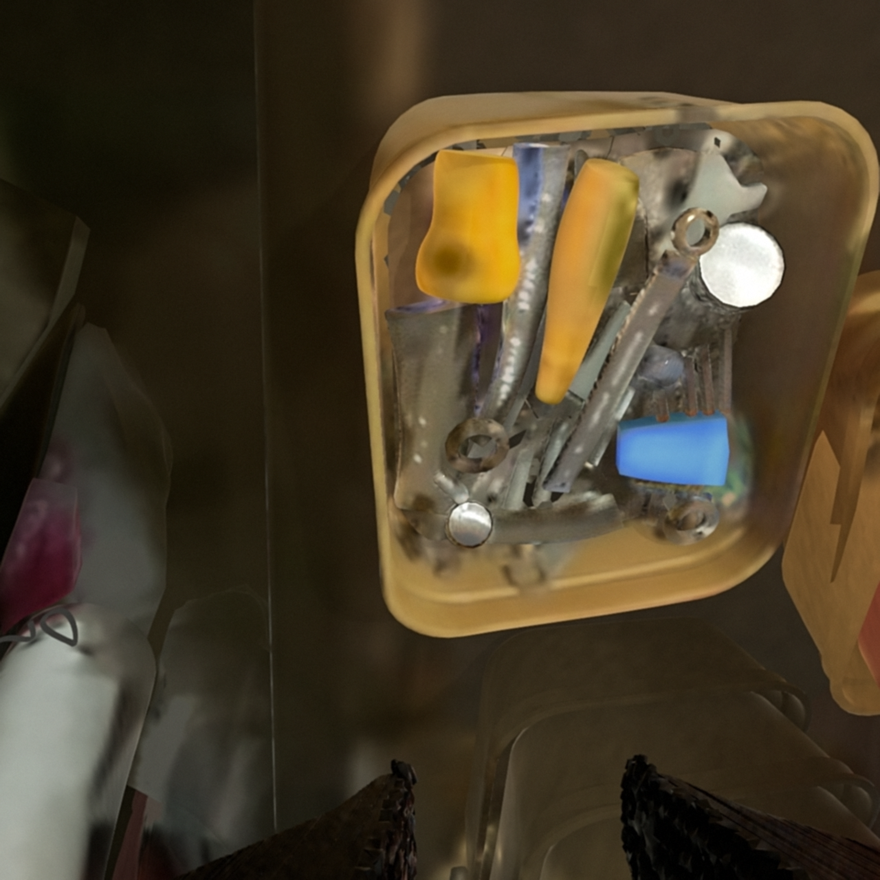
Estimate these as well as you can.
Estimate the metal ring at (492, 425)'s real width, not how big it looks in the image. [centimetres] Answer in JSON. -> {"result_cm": 2.2}
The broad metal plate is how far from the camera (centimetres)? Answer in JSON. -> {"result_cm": 30.0}
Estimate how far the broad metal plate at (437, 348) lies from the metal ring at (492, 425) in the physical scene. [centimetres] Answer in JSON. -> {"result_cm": 3.3}
